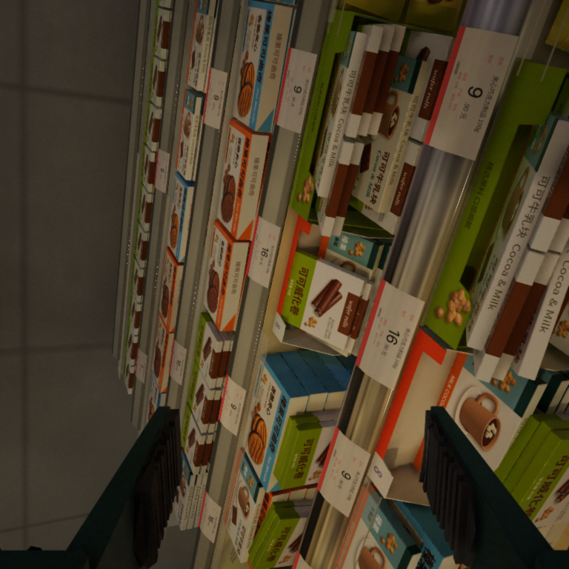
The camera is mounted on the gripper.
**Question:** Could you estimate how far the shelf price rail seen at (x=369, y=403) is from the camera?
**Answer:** 495 mm

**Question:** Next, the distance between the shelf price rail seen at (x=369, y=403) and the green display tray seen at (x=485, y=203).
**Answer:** 208 mm

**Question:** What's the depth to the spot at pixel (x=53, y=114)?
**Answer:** 1428 mm

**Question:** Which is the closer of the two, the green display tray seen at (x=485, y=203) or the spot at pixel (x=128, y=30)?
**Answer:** the green display tray seen at (x=485, y=203)

